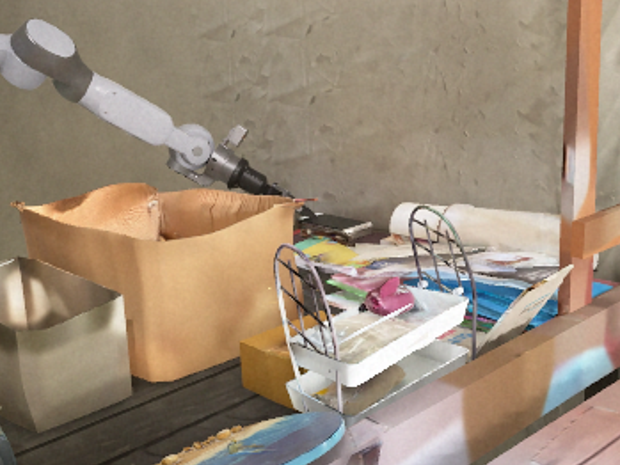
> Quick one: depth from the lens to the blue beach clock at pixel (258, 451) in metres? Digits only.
0.67
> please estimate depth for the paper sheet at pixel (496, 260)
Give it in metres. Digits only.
1.13
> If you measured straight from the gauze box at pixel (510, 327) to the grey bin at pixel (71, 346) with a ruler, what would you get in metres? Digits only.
0.50
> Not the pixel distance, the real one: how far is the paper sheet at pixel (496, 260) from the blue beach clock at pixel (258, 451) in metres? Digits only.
0.57
